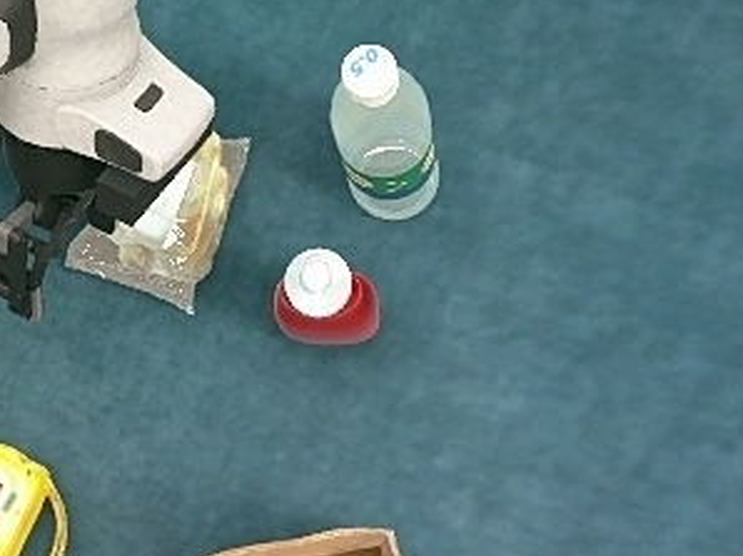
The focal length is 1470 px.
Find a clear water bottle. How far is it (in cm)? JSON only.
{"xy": [390, 190], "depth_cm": 100.5}
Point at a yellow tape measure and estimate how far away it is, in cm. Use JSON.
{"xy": [8, 504], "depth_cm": 105.6}
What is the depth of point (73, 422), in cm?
109.5
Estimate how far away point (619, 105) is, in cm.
107.7
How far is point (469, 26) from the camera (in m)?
1.10
